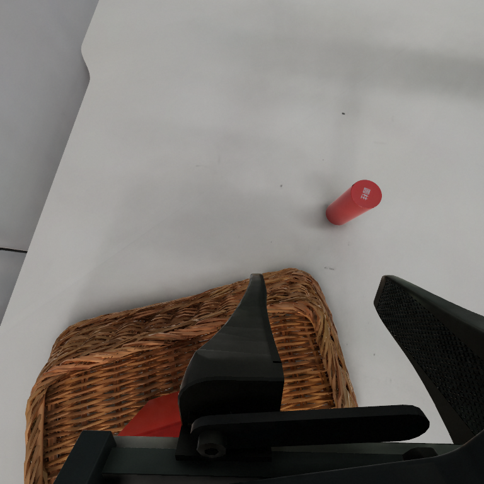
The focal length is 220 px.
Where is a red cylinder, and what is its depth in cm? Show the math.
Pixel: (344, 206)
Endpoints: (326, 216), (378, 187)
Span in pixels = √((378 − 326)² + (216 − 187)²) = 60 px
Actual span ≈ 6.4 cm
Depth = focal length × actual span / span in pixels = 220 × 6.4 / 60 = 23.5 cm
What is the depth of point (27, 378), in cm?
23.2
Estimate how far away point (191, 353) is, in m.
0.181
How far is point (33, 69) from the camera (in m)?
0.258
